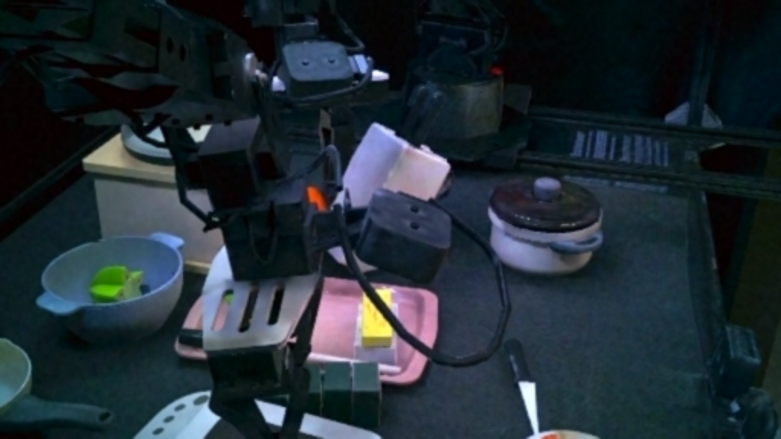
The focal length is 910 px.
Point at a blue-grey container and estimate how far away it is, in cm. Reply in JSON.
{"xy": [162, 256], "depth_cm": 87.1}
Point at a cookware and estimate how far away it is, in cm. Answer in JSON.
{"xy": [536, 212], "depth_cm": 90.9}
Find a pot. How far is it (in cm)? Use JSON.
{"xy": [525, 249], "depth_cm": 91.7}
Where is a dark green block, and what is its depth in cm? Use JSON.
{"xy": [336, 375], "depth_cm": 71.9}
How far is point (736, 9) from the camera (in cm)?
122.9
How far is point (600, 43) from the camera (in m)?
1.302
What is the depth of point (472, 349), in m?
0.820
